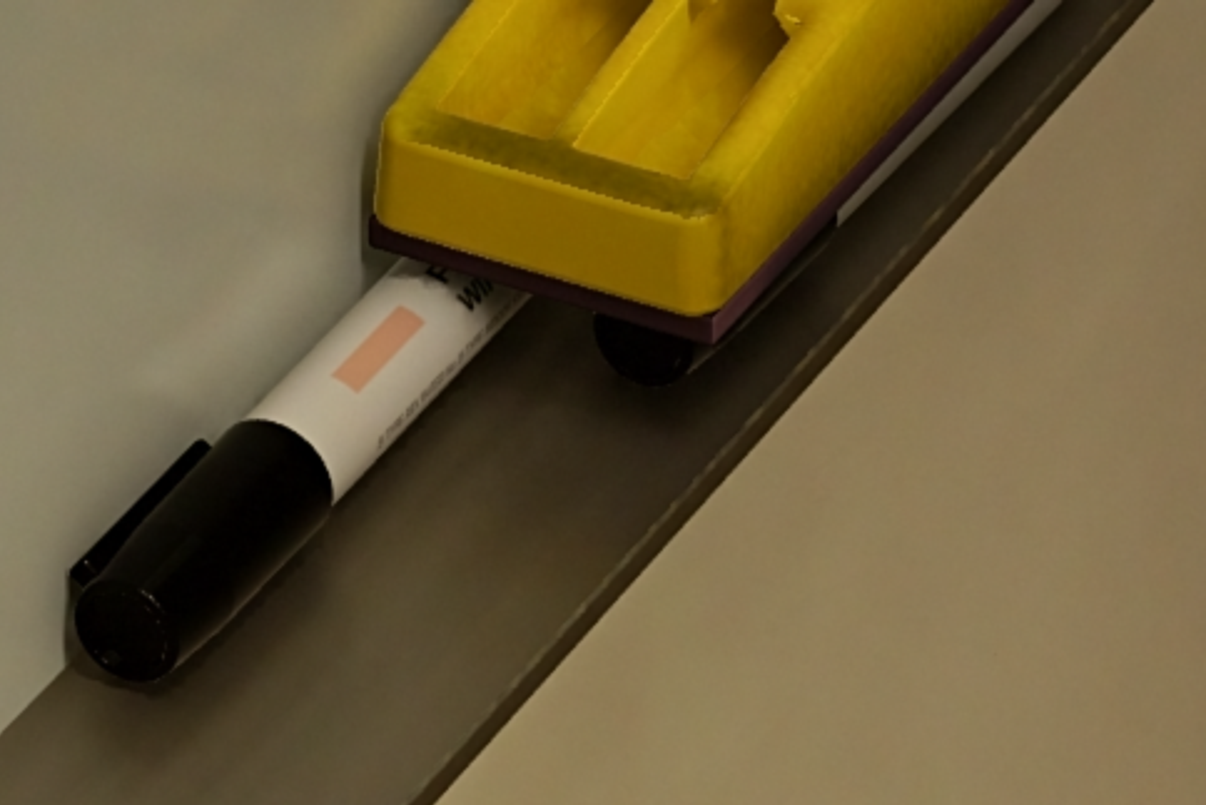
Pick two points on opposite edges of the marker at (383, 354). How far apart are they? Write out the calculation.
Physical size ≈ 1.6 cm
Edges: (344, 317), (432, 400)
Apparent size = √((432 - 344)² + (400 - 317)²) = 121 px
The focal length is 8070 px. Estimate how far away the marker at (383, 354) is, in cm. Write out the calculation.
Distance from the camera = focal length × physical size / apparent size = 8070 × 1.6 / 121 = 106.7 cm
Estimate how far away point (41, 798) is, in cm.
102.3
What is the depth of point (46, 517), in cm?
102.9
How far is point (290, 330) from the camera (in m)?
1.079
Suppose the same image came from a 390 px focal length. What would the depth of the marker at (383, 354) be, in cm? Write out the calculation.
Distance from the camera = focal length × physical size / apparent size = 390 × 1.6 / 121 = 5.2 cm
